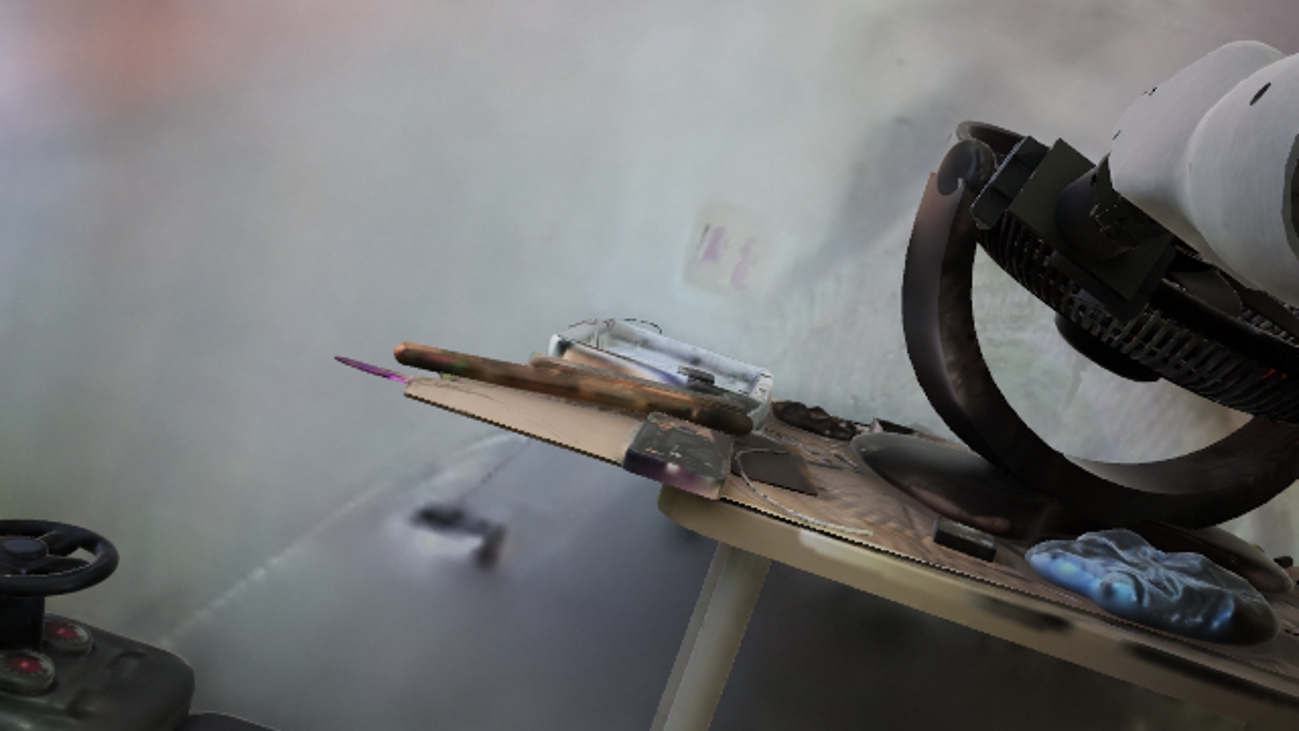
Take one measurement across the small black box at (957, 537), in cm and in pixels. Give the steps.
Actual span ≈ 5.5 cm
Edge pixels: (931, 528), (996, 551)
Span in the image = √((996 − 931)² + (551 − 528)²) = 69 px
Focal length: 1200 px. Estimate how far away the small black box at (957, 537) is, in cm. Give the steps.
Depth = focal length × actual span ÷ span in the image = 1200 × 5.5 ÷ 69 = 95.7 cm
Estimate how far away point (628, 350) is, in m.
1.343
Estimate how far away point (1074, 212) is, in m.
0.780
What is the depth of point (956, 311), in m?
1.015
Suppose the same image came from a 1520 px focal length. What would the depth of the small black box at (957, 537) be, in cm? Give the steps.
Depth = focal length × actual span ÷ span in the image = 1520 × 5.5 ÷ 69 = 121.2 cm
